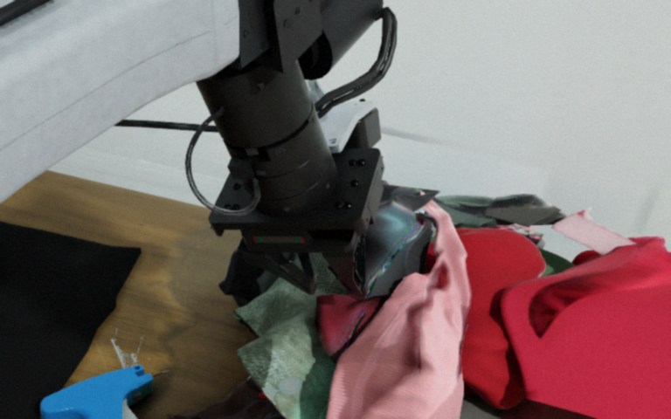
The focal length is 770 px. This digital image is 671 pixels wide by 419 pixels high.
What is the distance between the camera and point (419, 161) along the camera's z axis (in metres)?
1.007

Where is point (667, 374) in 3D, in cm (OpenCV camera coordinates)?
(25.1, 12.5, 58.1)

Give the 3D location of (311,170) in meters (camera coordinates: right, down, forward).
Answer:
(-0.014, -0.023, 0.449)

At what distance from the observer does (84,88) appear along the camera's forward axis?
0.937 ft

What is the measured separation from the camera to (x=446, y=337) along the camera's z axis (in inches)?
21.28

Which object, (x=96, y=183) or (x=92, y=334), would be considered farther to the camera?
(x=96, y=183)

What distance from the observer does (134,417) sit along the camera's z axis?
71.8 centimetres

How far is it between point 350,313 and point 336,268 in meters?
0.080

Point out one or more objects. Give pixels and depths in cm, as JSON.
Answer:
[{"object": "pink garment", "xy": [428, 360], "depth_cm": 51.6}]

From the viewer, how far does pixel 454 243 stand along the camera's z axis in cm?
60.1

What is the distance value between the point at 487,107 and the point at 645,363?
0.444 meters

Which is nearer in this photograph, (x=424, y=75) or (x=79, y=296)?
(x=79, y=296)

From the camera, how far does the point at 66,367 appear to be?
777 mm

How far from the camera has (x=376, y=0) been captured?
0.461 metres

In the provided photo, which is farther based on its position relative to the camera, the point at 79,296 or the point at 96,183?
the point at 96,183

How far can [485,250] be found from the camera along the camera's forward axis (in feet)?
2.160

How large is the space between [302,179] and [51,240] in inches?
23.57

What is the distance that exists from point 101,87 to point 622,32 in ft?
2.391
